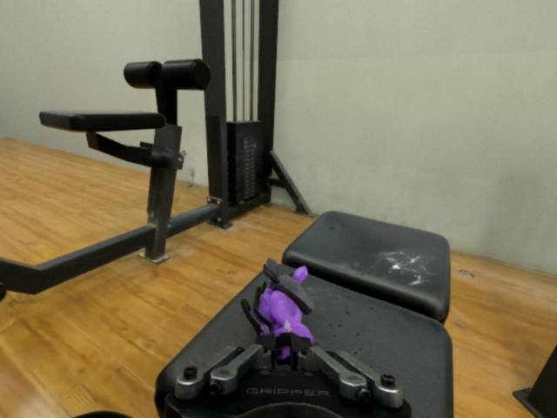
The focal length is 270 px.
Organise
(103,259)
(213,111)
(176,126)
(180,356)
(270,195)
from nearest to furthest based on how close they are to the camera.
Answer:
(180,356)
(103,259)
(176,126)
(213,111)
(270,195)

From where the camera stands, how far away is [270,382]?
115 millimetres

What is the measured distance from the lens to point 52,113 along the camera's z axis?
786 mm

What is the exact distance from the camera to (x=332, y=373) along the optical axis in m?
0.117

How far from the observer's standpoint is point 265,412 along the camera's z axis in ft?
0.250

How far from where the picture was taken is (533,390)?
0.653m

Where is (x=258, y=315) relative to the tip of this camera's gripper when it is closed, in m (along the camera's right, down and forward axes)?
(-0.020, -0.010, 0.013)

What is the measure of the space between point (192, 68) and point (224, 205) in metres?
0.720

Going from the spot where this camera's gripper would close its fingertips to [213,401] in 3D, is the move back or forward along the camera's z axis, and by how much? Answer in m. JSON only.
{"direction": "back", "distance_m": 0.117}

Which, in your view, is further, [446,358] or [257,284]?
[257,284]

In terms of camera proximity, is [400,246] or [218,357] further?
[400,246]

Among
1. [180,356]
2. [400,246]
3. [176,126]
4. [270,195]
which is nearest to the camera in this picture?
[180,356]

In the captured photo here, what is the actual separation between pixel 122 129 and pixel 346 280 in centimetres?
82.1

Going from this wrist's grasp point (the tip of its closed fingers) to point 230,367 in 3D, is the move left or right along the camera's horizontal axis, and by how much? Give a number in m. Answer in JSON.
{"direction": "left", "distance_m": 0.022}

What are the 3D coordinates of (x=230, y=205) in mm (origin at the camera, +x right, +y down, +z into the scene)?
(-279, -18, 1552)

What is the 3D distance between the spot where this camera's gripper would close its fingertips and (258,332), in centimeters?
1.8

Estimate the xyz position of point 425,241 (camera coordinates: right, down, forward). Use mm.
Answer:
(247, 55, 451)

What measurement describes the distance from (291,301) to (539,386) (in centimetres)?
79.5

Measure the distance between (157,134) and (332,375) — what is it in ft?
3.771

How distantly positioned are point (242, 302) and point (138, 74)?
3.707 ft

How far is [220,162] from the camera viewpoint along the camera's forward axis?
1360 millimetres

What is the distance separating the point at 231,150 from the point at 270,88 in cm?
46.5

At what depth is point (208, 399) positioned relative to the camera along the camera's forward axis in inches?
3.96

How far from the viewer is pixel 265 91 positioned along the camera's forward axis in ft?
5.284

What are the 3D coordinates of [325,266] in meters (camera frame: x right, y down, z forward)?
(0.069, 0.084, 0.389)

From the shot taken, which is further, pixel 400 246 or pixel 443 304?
pixel 400 246

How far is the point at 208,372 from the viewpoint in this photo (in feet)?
0.365
